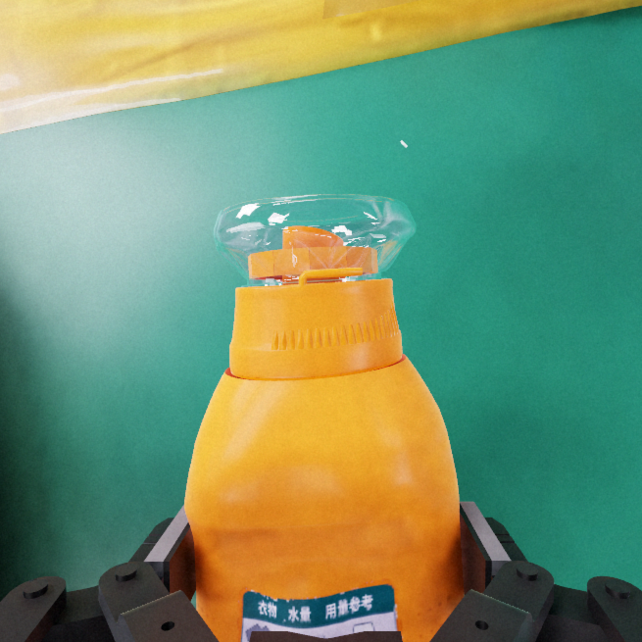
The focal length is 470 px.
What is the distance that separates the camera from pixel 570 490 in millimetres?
225

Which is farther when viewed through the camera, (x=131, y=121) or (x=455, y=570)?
(x=131, y=121)

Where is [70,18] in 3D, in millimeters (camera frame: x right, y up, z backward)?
(-156, 189, -294)

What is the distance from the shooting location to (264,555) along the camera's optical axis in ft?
0.412

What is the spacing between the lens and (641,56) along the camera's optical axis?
25.4 centimetres

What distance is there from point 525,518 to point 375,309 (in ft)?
0.521

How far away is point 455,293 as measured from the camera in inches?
9.66

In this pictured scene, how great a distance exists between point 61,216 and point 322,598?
25.3 centimetres

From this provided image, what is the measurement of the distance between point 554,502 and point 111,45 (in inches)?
14.07

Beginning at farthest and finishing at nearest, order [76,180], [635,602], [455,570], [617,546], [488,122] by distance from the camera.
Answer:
[76,180] > [488,122] > [617,546] > [455,570] > [635,602]

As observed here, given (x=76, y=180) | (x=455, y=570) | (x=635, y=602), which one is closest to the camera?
(x=635, y=602)

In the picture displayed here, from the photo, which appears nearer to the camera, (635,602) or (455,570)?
(635,602)

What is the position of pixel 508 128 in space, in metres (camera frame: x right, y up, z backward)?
(0.104, 0.107, -0.256)

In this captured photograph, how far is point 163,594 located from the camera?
4.27 inches

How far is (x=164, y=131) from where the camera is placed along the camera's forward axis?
27.9 centimetres

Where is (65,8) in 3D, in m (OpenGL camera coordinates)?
(-0.160, 0.196, -0.296)

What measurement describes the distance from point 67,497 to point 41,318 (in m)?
0.098

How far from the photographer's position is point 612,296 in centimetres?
23.7

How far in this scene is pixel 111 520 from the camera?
247mm

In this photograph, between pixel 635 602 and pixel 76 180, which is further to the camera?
pixel 76 180

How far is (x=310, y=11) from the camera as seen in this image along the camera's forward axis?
27.7 centimetres

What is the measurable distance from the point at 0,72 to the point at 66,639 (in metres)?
0.324

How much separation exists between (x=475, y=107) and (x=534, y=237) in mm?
82
